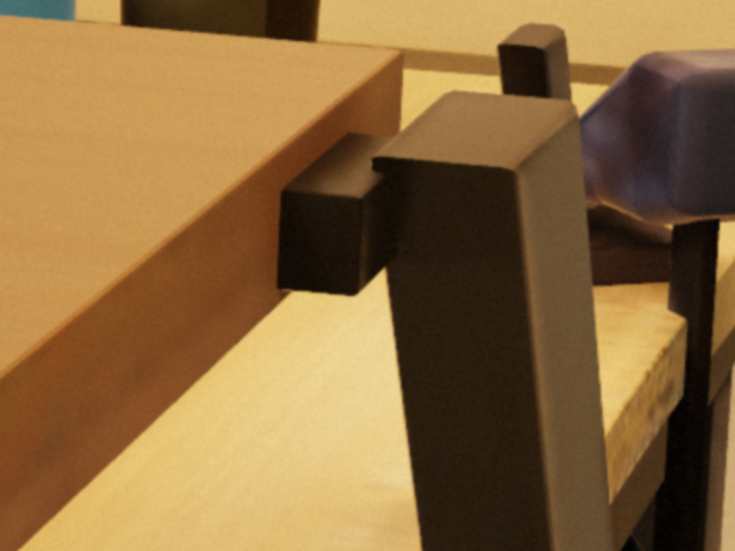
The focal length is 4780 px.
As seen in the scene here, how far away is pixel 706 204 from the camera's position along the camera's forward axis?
2.356 ft

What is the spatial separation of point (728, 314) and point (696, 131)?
2.58 inches

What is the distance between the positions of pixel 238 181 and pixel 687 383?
298mm

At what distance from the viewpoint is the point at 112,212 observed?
1.400 ft

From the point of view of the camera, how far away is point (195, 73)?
0.492 meters

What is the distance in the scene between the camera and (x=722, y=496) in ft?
3.685

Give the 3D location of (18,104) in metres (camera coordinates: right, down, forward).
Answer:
(-0.034, -0.017, 0.472)

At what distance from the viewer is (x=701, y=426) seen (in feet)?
2.409

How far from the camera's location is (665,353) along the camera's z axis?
0.713 m

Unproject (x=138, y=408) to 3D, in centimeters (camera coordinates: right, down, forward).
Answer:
(-2.0, 1.1, 41.2)

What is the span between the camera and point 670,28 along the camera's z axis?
1086 millimetres

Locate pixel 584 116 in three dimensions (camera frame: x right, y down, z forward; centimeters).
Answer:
(3.4, -2.5, 74.2)

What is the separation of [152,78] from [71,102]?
0.053ft

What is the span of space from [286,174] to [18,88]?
3.5 centimetres

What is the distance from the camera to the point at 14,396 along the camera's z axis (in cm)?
37.3

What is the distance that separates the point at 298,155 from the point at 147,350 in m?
0.056

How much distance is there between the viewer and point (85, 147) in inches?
17.85
